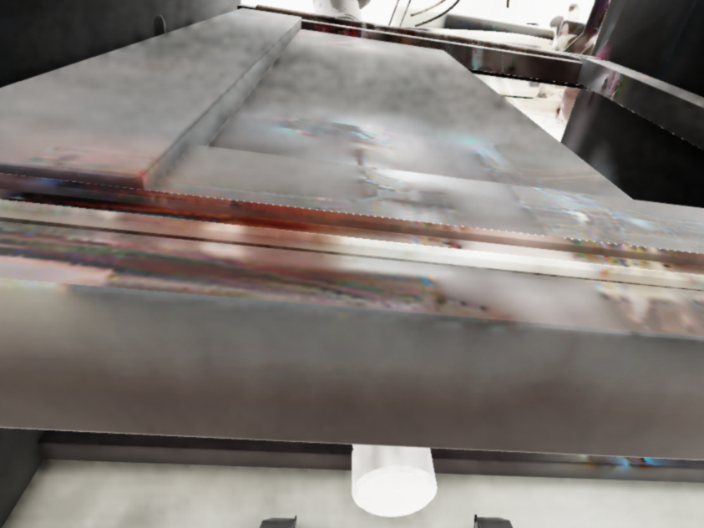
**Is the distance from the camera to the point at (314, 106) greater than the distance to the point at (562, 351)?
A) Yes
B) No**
A

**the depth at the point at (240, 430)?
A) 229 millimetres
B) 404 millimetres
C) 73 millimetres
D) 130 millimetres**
C

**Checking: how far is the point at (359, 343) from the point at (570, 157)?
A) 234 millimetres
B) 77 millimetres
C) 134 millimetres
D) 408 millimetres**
C

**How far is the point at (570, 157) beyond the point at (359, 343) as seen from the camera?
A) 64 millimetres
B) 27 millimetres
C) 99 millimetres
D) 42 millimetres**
C

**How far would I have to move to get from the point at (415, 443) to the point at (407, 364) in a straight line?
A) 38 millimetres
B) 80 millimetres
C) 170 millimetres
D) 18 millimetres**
D

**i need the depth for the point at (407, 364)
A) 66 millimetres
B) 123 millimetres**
A

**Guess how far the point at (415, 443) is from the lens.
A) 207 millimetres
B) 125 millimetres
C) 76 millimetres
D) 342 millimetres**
C

